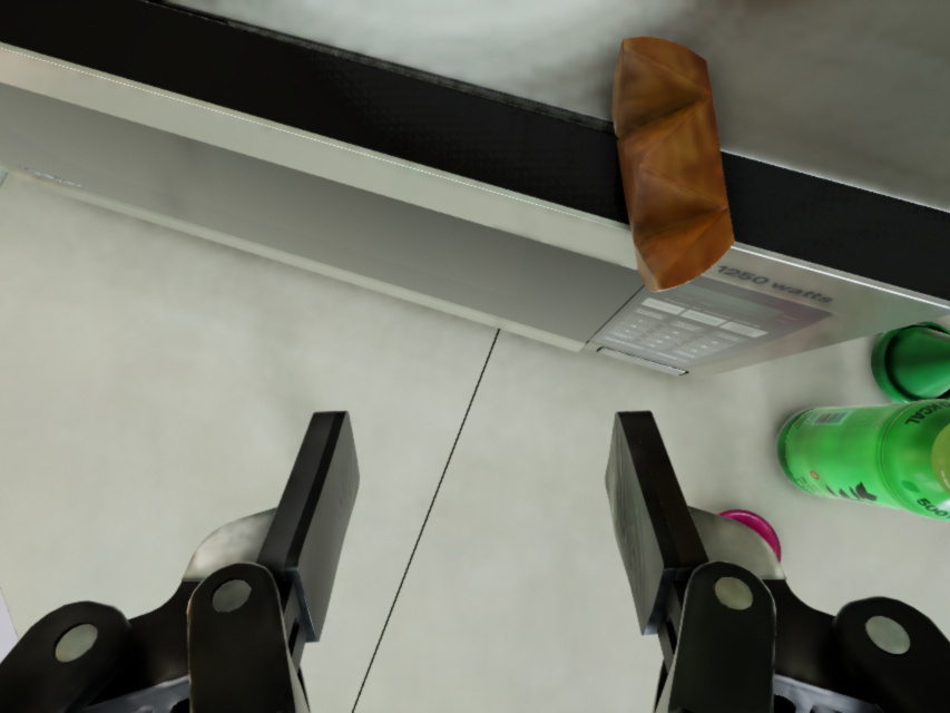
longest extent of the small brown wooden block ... 72 millimeters
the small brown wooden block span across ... 32 millimeters
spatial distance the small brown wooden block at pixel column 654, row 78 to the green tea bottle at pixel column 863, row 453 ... 288 millimeters
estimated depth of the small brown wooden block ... 182 millimeters
